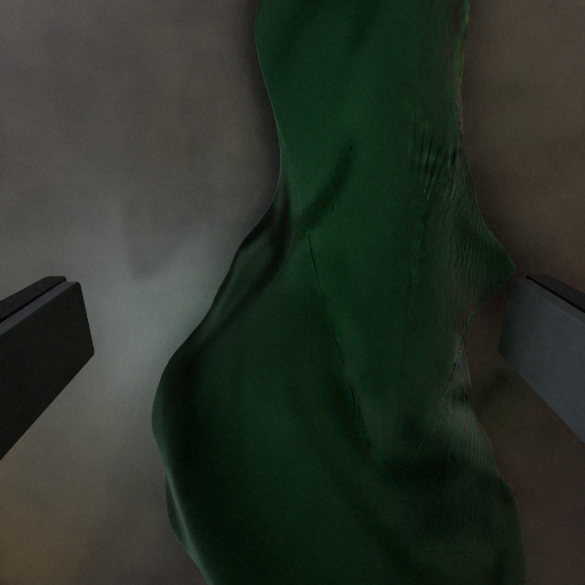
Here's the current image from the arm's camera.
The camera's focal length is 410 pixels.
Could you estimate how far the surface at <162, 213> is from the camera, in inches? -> approx. 4.1in
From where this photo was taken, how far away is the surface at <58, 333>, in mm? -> approx. 76mm
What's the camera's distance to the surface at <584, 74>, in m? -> approx. 0.094m
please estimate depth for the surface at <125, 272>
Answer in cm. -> approx. 10.9cm
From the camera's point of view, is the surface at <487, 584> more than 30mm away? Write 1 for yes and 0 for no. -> 1
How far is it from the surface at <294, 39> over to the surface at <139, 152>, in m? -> approx. 0.047m
